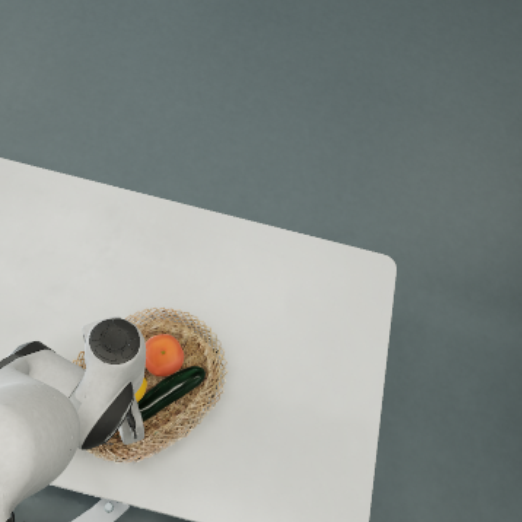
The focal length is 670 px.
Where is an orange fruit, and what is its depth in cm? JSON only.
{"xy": [161, 355], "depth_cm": 120.3}
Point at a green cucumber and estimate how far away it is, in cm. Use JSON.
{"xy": [150, 401], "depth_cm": 117.7}
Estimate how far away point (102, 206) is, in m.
1.380
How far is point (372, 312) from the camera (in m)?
1.339
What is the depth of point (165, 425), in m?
1.182
